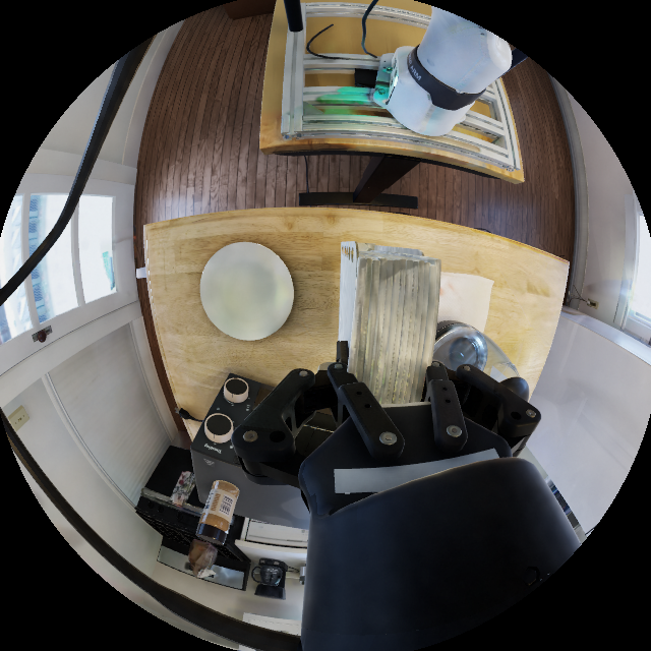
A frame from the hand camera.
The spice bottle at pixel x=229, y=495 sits 26.1 cm from the camera.
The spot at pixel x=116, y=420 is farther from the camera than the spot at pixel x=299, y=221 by 62.9 cm.
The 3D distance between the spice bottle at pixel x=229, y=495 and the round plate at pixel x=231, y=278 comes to 35.7 cm.
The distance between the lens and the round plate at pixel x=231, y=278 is 37.6 cm.
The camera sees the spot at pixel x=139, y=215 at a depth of 106.6 cm.
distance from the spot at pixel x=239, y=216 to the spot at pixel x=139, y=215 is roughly 141.0 cm
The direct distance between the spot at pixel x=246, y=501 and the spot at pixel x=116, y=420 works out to 142.5 cm.
